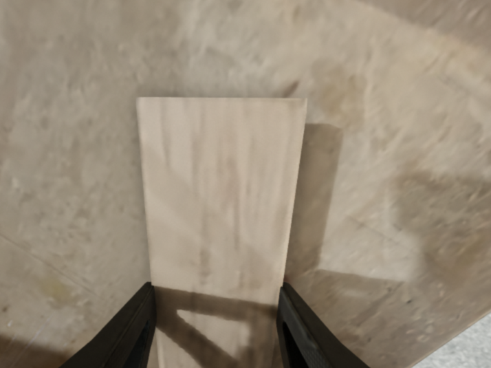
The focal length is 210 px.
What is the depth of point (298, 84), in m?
0.09
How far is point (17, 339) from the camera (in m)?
0.13
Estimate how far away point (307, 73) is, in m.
0.09
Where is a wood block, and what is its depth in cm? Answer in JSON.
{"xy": [191, 179], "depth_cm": 7.7}
